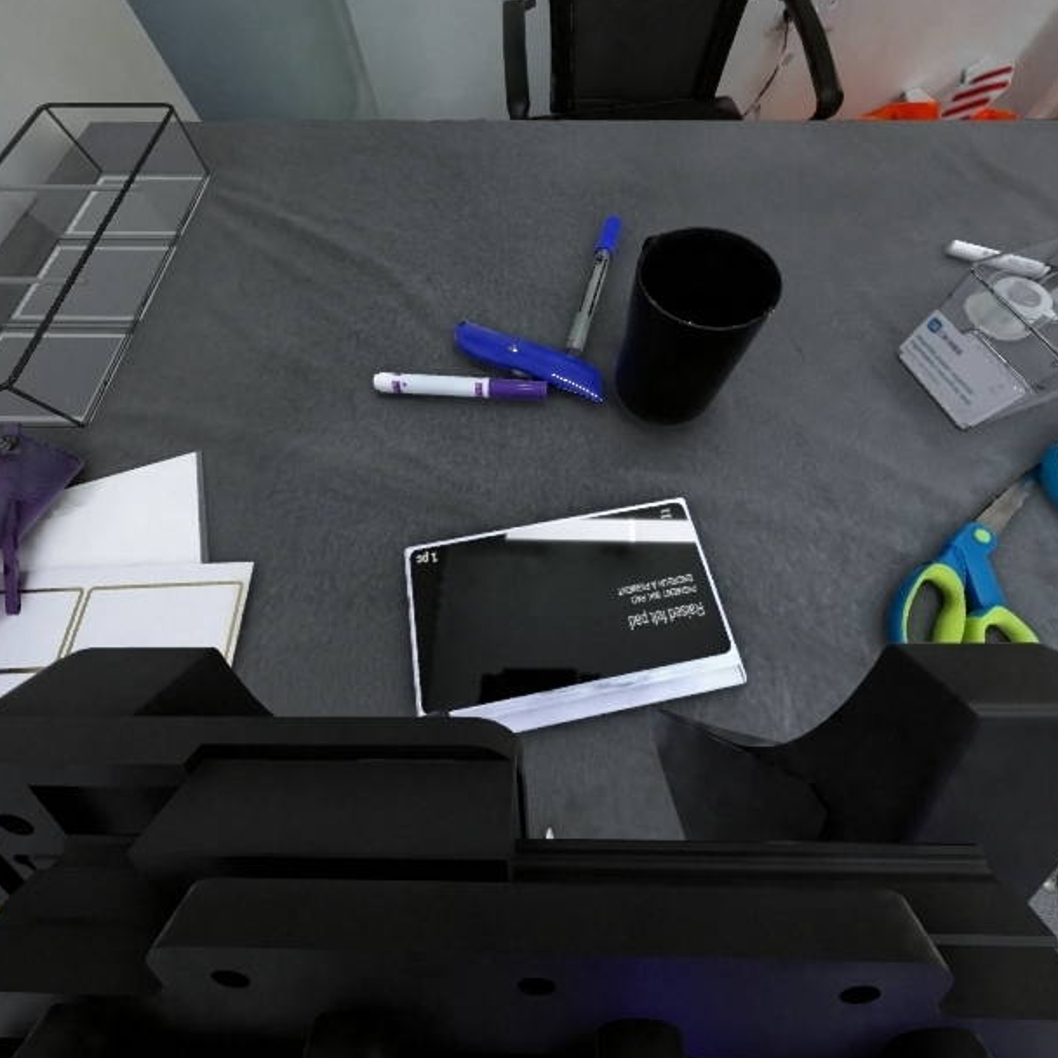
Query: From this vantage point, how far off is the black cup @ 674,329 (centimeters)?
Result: 22.9cm
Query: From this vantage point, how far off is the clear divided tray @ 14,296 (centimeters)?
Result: 33.1cm
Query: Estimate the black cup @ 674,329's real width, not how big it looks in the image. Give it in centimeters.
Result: 7.6cm
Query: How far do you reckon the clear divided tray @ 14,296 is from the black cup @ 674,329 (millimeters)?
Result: 515mm
